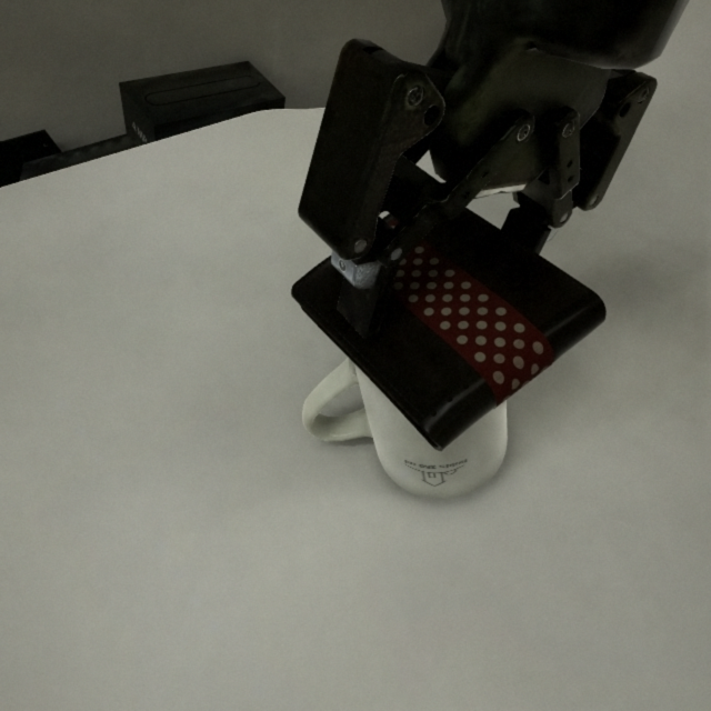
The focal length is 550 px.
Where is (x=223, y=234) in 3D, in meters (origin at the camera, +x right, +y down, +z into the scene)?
(-0.119, -0.109, 0.500)

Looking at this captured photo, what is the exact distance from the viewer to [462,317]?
222mm

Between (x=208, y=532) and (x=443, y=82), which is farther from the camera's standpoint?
(x=208, y=532)

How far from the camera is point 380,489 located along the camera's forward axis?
350mm

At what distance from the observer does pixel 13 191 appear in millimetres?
599

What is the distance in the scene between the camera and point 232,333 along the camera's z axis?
438 millimetres

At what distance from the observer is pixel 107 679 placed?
1.056ft

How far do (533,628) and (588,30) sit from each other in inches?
10.89

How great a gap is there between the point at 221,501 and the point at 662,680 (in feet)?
0.871

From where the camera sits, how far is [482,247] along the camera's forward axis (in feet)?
0.792

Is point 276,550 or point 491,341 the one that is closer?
point 491,341

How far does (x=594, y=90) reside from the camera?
7.96 inches

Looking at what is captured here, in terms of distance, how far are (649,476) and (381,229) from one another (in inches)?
9.45

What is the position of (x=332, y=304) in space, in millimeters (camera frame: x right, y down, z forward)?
(-10, -22, 246)

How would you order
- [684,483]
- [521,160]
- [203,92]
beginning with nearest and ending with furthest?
[521,160], [684,483], [203,92]

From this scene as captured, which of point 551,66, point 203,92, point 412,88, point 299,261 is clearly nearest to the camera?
point 412,88

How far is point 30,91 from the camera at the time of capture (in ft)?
2.686

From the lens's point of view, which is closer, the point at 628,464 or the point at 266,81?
the point at 628,464

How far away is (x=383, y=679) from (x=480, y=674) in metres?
0.051

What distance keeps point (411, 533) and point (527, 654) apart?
0.086 metres

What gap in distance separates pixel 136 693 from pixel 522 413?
0.283 metres

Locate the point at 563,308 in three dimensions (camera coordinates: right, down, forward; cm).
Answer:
(8.2, -1.9, 21.8)

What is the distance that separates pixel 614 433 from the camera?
1.115 feet
